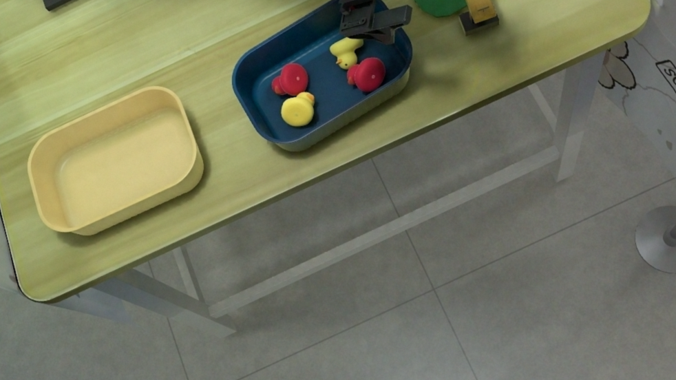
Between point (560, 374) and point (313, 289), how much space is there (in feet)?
1.877

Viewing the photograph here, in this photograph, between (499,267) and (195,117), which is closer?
(195,117)

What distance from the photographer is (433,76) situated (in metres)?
1.090

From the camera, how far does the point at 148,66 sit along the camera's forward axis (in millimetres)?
1188

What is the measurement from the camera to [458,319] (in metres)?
1.711

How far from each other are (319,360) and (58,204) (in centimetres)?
80.2

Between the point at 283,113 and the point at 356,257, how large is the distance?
772 millimetres

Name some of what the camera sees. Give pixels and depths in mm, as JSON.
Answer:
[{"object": "yellow rubber duck", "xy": [341, 49], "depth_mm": 1086}, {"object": "yellow storage box", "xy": [94, 194], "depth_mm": 1135}, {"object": "red duck", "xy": [370, 76], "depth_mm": 1072}, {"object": "small stand", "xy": [482, 14], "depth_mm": 1034}]

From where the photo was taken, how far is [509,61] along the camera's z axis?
3.528 ft

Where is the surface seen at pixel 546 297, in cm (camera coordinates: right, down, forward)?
(45.5, 23.3, 168.9)

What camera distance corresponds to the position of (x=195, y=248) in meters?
1.884

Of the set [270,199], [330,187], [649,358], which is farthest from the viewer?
[330,187]

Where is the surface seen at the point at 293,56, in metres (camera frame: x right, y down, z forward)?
(-0.065, -0.196, 1.137)

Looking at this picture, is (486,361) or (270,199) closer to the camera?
(270,199)

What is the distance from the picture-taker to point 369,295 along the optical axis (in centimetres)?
176.6

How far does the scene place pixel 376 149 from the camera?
1.074m

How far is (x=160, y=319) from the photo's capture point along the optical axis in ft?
6.054

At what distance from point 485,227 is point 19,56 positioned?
103.6 centimetres
